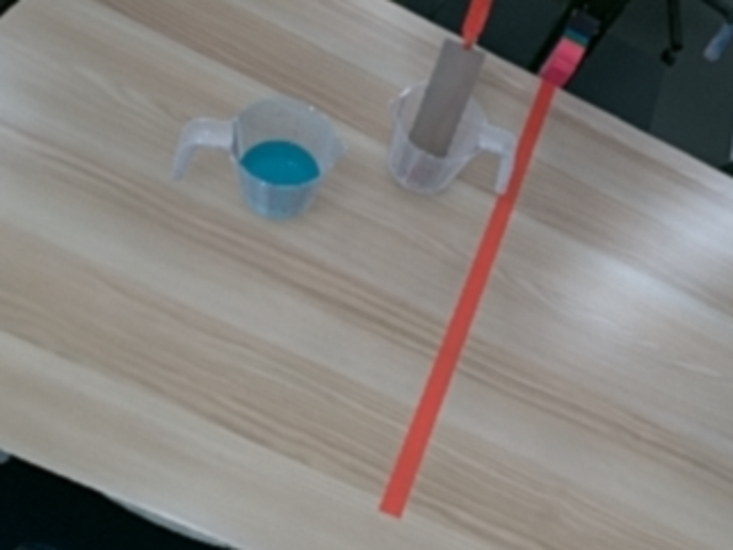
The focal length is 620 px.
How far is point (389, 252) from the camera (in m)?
0.618
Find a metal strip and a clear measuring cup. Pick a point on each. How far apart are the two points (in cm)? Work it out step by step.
Metal strip: pixel (446, 90), depth ≈ 61.7 cm
Clear measuring cup: pixel (295, 165), depth ≈ 59.8 cm
Difference across the image ≈ 16.5 cm
Depth difference = 61.7 - 59.8 = 1.9 cm
Straight-line distance = √(difference across the image² + depth difference²) = √(16.5² + 1.9²) = 16.6 cm
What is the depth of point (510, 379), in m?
0.596
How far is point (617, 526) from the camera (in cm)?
56.4
